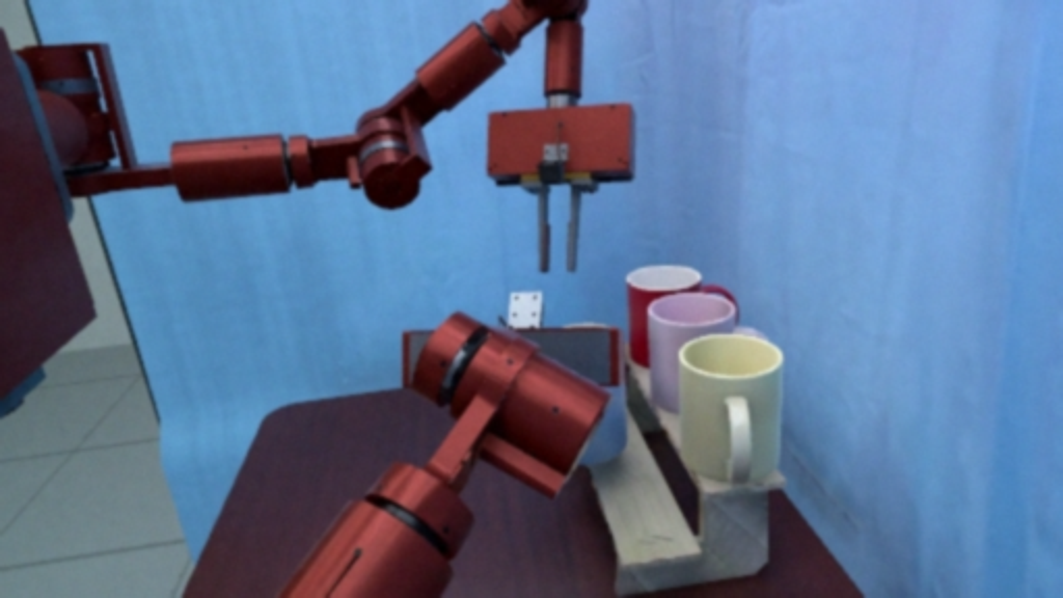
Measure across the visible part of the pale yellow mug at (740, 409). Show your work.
Physical size ≈ 7.8 cm
Endpoints: (679, 409), (780, 409)
Size in the image = 780 − 679 = 101 px
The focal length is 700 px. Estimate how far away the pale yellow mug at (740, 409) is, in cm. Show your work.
Depth = focal length × physical size ÷ size in the image = 700 × 7.8 ÷ 101 = 54.1 cm
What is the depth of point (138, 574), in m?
1.779
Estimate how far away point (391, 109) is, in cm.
81.0
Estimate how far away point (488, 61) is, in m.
0.779
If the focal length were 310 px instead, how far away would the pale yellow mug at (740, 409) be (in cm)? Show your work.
Depth = focal length × physical size ÷ size in the image = 310 × 7.8 ÷ 101 = 23.9 cm
